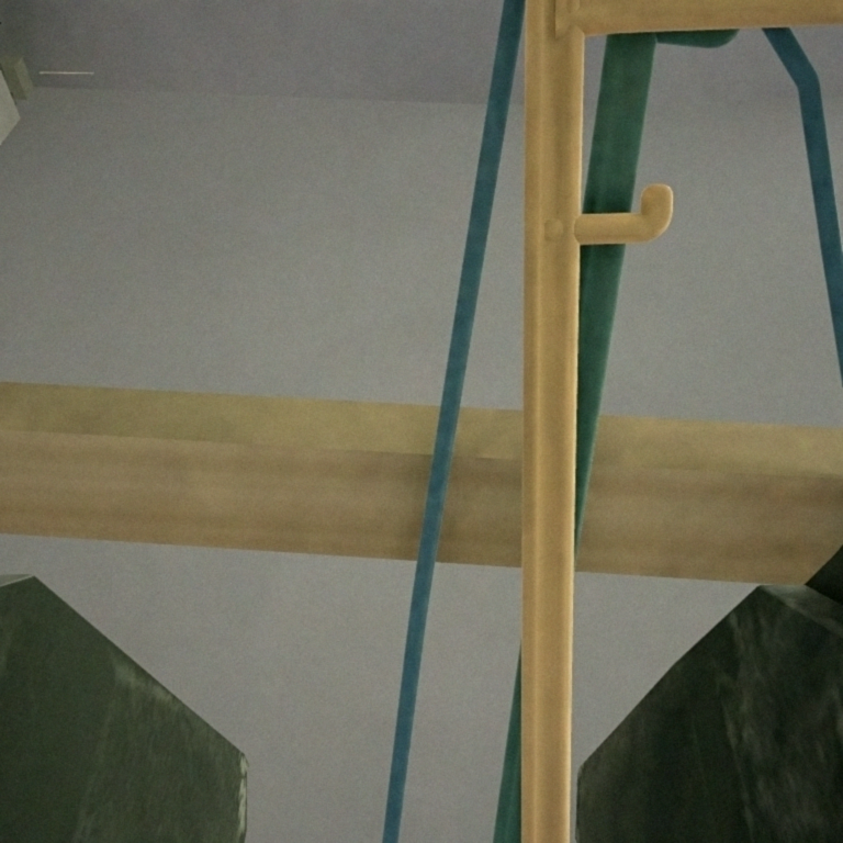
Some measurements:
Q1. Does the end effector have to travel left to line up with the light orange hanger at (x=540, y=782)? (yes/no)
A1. no

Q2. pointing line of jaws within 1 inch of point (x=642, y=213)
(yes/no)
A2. no

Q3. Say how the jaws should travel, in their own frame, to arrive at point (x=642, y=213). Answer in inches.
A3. right 1.5, then up 2.5, then forward 1.7

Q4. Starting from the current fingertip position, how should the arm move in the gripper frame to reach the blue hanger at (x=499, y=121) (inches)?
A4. right 0.7, then up 3.2, then forward 2.9

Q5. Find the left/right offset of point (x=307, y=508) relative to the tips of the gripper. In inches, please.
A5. left 1.0

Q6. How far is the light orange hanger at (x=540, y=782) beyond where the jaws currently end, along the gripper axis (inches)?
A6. 1.7

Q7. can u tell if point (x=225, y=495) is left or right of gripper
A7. left

